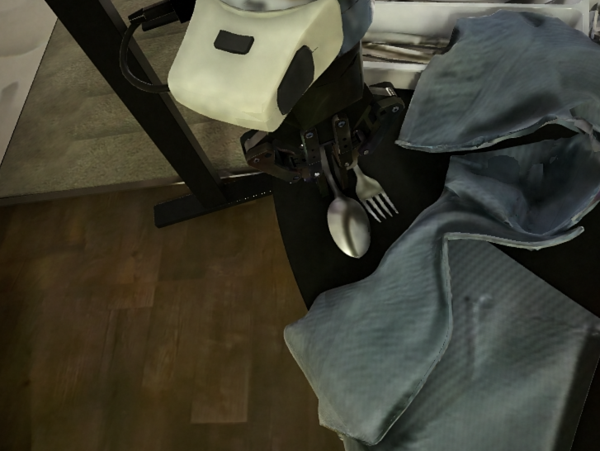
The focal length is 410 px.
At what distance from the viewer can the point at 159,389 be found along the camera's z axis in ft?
3.565

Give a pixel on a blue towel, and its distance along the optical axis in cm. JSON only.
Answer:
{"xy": [469, 379], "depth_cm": 31.0}

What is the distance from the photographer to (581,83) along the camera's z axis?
0.338m

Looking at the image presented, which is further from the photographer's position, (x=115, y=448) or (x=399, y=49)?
(x=115, y=448)

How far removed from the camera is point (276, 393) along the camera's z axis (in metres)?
1.030

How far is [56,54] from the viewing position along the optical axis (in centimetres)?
186.0

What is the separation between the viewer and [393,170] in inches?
16.17

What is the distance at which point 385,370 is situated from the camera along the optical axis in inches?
11.64

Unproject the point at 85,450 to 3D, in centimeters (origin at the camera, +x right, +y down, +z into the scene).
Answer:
(-55.3, 57.9, 104.8)

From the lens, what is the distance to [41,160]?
1560 mm

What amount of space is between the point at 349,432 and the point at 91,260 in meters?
1.236

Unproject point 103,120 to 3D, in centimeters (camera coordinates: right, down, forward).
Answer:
(-76.6, -41.0, 160.2)

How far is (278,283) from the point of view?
116.6 centimetres

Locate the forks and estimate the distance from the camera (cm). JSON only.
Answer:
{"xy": [365, 191], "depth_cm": 40.2}

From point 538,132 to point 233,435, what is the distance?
3.082 ft

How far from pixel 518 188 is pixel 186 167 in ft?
3.044

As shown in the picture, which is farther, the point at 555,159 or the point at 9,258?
the point at 9,258

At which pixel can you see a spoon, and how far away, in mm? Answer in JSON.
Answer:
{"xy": [341, 225], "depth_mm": 373}

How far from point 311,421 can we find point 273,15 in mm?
976
